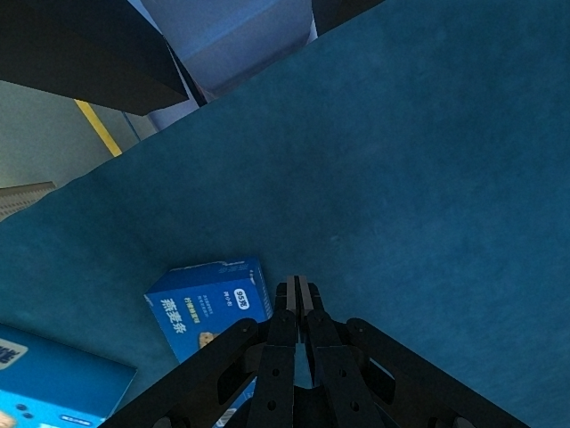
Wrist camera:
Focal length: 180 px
Estimate the camera's range to pixel (106,379).
=> Approximately 222 mm.
Estimate the camera's range to pixel (236,364).
=> Approximately 85 mm.
Estimate the camera's range to pixel (230,292).
=> Approximately 164 mm.
Estimate the camera's range to pixel (27,24).
=> Approximately 191 mm.
Estimate the camera's range to pixel (27,405).
=> Approximately 187 mm.
Estimate the camera's range to pixel (459,410).
=> Approximately 56 mm.
Say the depth of pixel (312,315).
=> Approximately 93 mm.
